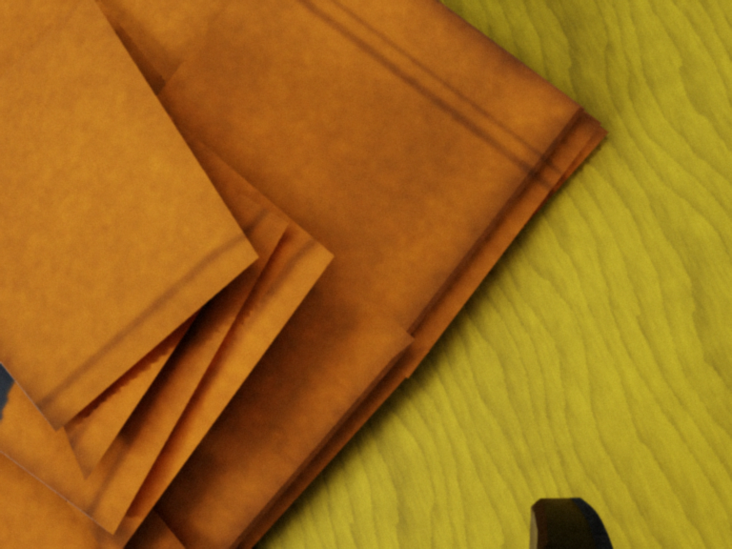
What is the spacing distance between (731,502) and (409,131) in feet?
0.339

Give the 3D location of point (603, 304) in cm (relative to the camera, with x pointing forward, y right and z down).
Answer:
(19.7, 5.3, 0.7)

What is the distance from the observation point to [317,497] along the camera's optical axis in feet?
0.698

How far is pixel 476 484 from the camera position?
20.0 centimetres

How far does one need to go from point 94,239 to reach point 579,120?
0.358 feet

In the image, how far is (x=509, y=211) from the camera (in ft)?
0.652

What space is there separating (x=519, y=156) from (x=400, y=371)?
0.180ft

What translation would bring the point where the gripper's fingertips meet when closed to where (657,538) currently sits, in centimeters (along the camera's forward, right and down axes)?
(7.1, 1.6, 1.9)

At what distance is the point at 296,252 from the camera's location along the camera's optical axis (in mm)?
173

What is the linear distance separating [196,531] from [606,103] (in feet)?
0.449

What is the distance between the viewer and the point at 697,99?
0.197 m

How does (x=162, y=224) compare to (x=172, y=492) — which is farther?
(x=172, y=492)

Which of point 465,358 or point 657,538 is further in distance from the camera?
point 465,358

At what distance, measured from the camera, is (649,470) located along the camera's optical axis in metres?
0.187

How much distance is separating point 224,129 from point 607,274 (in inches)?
3.62

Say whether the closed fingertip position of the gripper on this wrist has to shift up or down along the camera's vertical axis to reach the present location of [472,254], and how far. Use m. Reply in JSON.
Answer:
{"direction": "up", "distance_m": 0.041}

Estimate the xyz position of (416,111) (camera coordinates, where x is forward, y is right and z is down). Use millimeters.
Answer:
(196, 11, -36)

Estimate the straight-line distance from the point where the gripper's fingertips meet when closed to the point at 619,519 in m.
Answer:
0.077

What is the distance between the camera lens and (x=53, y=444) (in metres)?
0.186

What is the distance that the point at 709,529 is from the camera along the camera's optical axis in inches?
7.13

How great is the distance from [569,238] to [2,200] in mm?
127

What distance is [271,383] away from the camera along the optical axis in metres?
0.197

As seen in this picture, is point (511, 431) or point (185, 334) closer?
point (185, 334)

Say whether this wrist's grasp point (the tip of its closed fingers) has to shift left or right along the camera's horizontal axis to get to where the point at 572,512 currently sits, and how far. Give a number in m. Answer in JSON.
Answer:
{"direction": "left", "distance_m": 0.021}

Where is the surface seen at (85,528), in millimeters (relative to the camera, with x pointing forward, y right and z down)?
(195, -62, 56)
